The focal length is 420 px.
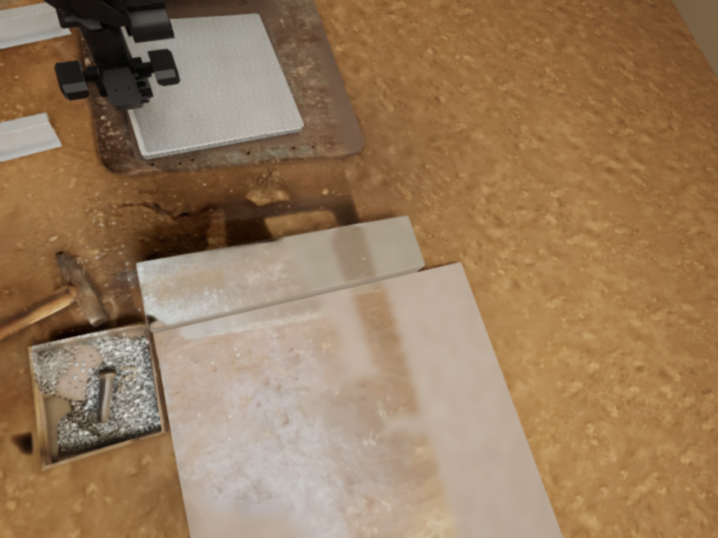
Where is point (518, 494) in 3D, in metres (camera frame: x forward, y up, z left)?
(0.796, -0.425, -0.300)

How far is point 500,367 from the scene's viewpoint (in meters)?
0.888

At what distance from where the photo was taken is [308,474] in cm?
70.6

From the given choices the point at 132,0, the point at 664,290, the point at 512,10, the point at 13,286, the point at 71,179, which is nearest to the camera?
the point at 132,0

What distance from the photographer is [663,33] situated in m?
1.467

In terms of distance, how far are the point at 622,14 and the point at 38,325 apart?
6.102ft

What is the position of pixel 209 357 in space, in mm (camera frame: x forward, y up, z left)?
(720, -151, 254)

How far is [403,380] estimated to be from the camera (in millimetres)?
802

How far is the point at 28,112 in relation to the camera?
30.69 inches

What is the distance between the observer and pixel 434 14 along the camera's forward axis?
1.170 m

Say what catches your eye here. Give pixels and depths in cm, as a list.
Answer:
- grey rectangular block (237, 269): 74.7 cm
- hammer (7, 329): 64.8 cm
- brown tray (50, 422): 64.1 cm

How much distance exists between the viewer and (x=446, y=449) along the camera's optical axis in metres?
0.784

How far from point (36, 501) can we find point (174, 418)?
0.676 ft

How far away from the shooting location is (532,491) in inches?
31.70

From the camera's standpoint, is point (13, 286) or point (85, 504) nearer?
point (85, 504)

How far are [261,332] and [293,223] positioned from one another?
0.232 m

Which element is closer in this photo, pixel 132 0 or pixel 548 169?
pixel 132 0

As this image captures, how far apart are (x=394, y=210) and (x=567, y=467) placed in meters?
0.641
